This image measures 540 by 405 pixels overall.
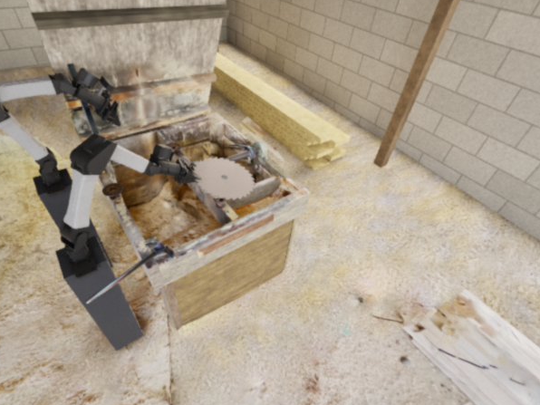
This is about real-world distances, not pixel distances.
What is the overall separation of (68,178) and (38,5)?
2.255 ft

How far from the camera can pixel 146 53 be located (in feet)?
4.543

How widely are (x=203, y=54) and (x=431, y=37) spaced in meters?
1.629

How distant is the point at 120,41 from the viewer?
4.172 feet

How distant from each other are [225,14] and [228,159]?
2.193 ft

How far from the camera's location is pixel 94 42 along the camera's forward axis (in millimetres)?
1218

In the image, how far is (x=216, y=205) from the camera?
1.325 m

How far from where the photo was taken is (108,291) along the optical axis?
1195 mm

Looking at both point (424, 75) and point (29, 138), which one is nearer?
point (29, 138)

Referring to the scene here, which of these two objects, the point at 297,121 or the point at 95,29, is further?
the point at 297,121

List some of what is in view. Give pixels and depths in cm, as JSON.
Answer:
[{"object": "grey circular saw blade", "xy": [218, 188], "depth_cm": 135.9}]

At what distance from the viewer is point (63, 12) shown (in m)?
1.066

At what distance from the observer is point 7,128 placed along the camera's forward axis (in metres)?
1.119

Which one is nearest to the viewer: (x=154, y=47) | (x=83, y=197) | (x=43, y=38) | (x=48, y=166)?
(x=83, y=197)

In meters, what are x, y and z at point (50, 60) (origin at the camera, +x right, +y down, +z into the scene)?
(-0.876, -0.568, 1.184)

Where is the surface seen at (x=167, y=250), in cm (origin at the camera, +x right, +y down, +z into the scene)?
(-38.7, 18.0, 111.8)

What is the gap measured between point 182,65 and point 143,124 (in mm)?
406

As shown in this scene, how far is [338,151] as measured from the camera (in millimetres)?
2872
